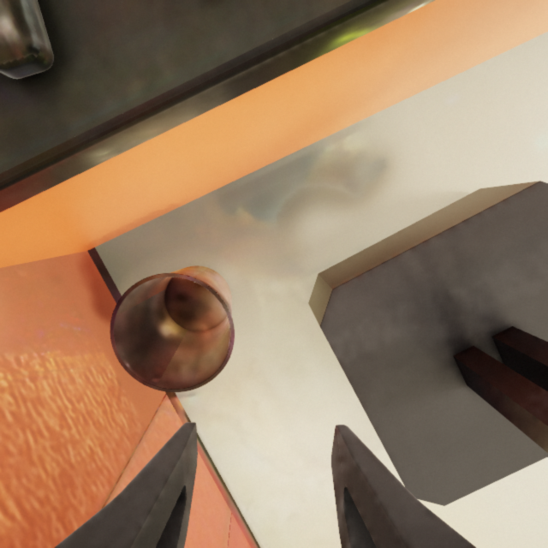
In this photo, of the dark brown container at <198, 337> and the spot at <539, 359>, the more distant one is the dark brown container at <198, 337>.
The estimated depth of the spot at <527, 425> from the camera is 0.591 meters.
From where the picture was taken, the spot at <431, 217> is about 0.911 meters away.
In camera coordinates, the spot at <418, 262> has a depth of 0.747 meters.
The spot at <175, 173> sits 0.505 meters from the camera.
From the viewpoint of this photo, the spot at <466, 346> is 0.781 meters away.
